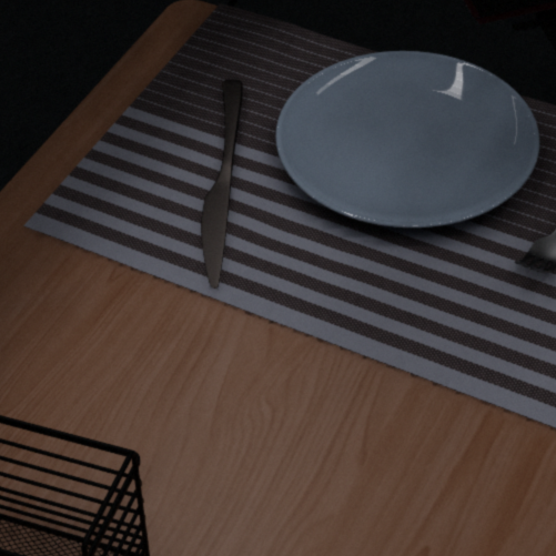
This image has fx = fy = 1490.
Prompt: Looking at this photo, what's the depth of the table knife located at (x=216, y=235)?
Response: Approximately 1.089m.

Prompt: Ranking the plate located at (x=424, y=124) and the spot at (x=84, y=24) by distance from the camera, which comes out farther?
Response: The spot at (x=84, y=24).

Prompt: What's the camera depth reading for the fork located at (x=548, y=246)?
Response: Approximately 1.073m.

Prompt: Please compute the straight-line distance between the fork located at (x=548, y=246) and the table knife located at (x=216, y=235).
Response: Approximately 0.241m.

